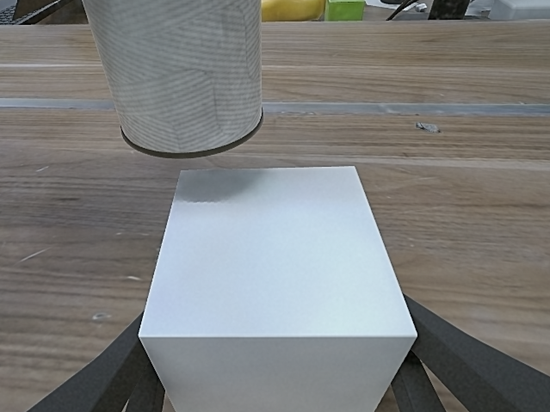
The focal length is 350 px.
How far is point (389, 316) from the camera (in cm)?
8.3
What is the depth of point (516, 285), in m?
0.169
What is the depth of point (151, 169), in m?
0.256
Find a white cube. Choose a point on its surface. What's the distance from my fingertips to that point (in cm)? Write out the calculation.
Where the fingertips would meet: pixel (269, 304), depth ≈ 11.3 cm
White cube: pixel (245, 345), depth ≈ 8.4 cm
Forward = object depth − fingertip depth = 8.4 − 11.3 = -2.9 cm
Right of the fingertips ≈ -0.8 cm
Down from the fingertips ≈ 0.1 cm
Straight-line distance = √(forward² + right² + down²) = √((-2.9)² + (-0.8)² + 0.1²) = 3.0 cm
